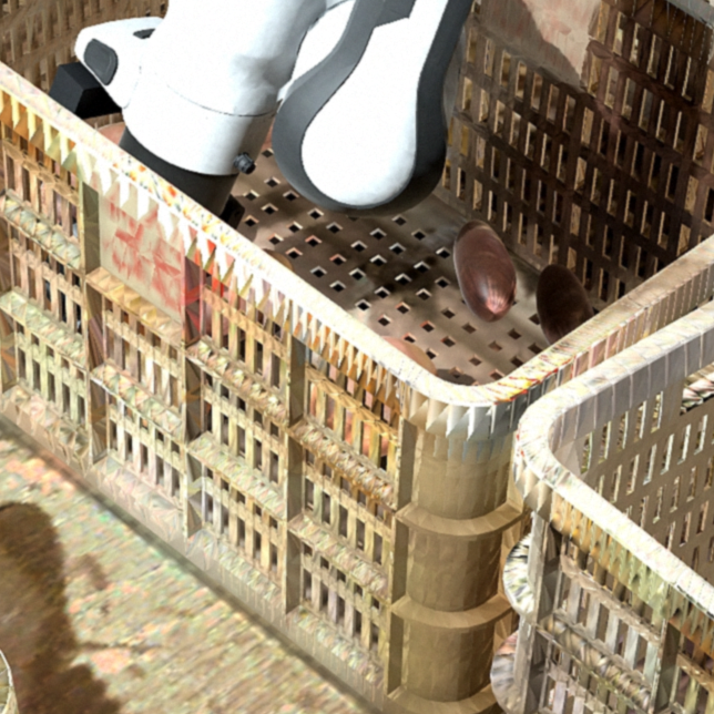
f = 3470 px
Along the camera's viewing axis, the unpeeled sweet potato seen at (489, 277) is 222cm out.
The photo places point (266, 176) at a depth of 235cm.
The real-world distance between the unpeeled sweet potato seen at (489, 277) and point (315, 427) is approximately 30cm.
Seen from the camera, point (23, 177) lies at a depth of 206cm.
